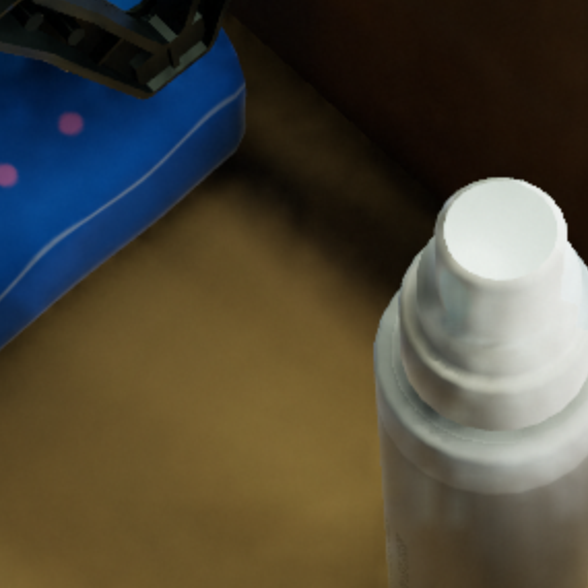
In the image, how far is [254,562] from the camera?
346 mm

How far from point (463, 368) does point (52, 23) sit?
81 mm

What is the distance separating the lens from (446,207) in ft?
0.786

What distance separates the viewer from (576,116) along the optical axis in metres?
0.313

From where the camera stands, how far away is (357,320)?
36.3 cm

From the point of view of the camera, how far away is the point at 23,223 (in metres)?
0.339

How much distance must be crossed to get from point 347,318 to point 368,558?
1.56 inches

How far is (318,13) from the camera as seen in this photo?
0.361 meters

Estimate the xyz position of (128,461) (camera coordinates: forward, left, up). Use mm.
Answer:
(355, 25, -25)

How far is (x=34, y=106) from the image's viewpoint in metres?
0.342

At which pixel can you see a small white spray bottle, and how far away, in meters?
(496, 459), 0.255 meters

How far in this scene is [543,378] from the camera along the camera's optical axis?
9.72 inches

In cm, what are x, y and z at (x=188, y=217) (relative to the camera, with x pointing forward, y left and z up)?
(37.4, 1.7, 1.2)
